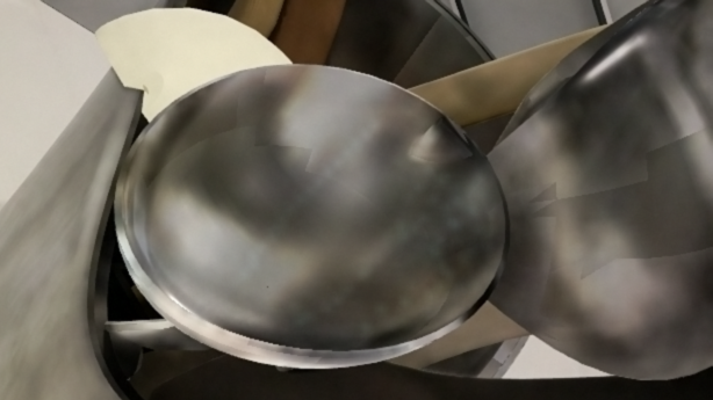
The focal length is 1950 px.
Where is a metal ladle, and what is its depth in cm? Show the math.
Position in the image: (300, 271)
Opposite edges: (295, 63), (312, 368)
Size in pixels = √((312 - 295)² + (368 - 63)²) = 305 px
Physical size ≈ 5.1 cm
Depth = focal length × physical size / size in pixels = 1950 × 5.1 / 305 = 32.6 cm
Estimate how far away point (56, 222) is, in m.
0.476
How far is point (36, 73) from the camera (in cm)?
69.4
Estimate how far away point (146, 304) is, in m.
0.555
